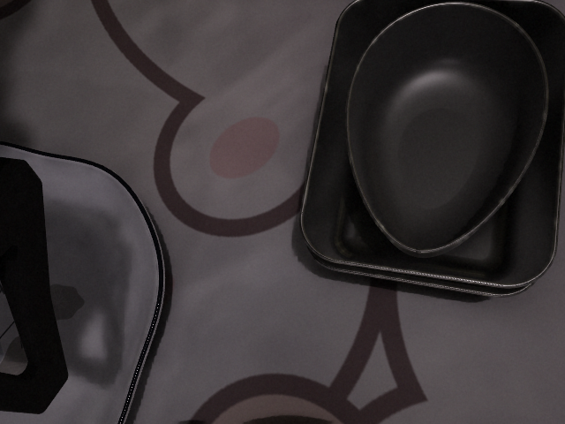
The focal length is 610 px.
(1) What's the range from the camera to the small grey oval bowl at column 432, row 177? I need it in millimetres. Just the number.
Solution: 295
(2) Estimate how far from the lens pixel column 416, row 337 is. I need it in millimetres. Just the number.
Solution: 299
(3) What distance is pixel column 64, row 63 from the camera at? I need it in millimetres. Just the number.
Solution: 387
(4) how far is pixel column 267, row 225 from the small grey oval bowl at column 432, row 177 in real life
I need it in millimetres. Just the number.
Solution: 90
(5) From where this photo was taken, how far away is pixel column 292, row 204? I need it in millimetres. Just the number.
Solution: 331
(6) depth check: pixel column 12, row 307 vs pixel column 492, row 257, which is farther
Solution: pixel column 492, row 257
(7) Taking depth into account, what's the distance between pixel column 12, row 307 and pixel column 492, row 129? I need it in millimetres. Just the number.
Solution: 226
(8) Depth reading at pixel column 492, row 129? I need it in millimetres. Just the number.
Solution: 296
